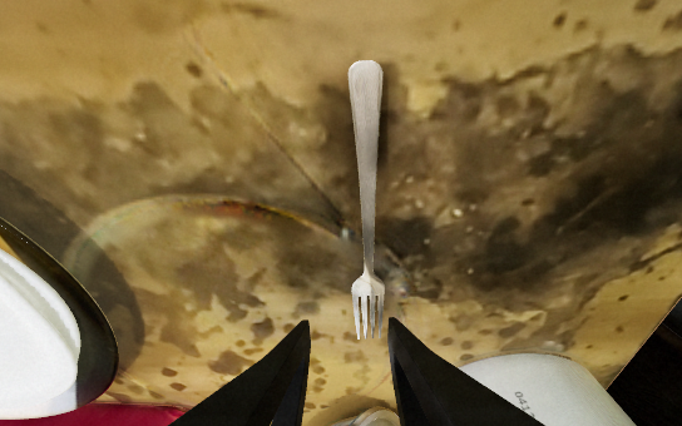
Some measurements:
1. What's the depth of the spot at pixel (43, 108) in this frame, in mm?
~143 mm
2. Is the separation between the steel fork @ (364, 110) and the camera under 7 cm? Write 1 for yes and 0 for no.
0
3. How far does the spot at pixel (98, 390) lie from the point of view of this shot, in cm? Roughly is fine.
~21 cm
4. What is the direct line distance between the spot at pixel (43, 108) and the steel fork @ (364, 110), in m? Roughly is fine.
~0.16 m
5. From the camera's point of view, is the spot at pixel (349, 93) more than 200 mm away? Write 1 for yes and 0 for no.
0
